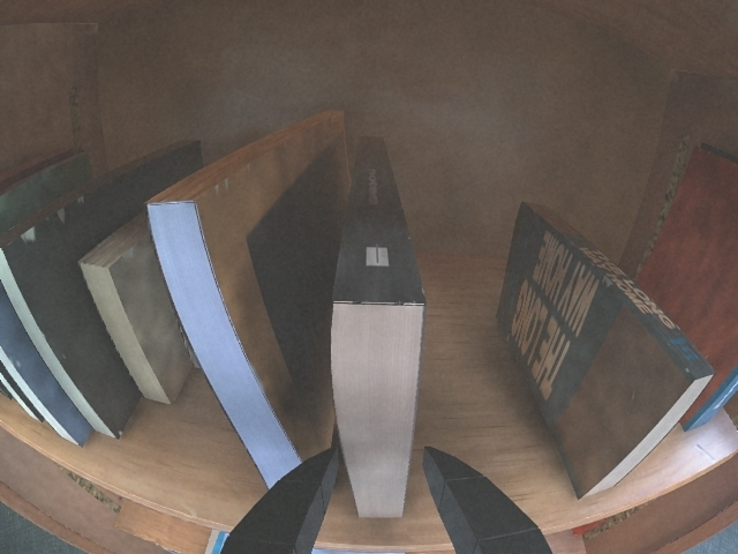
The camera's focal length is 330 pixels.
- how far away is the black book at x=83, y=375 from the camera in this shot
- Approximately 5.0 inches.
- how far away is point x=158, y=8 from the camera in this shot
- Approximately 8.8 inches.
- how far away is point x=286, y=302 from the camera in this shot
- Approximately 4.3 inches.
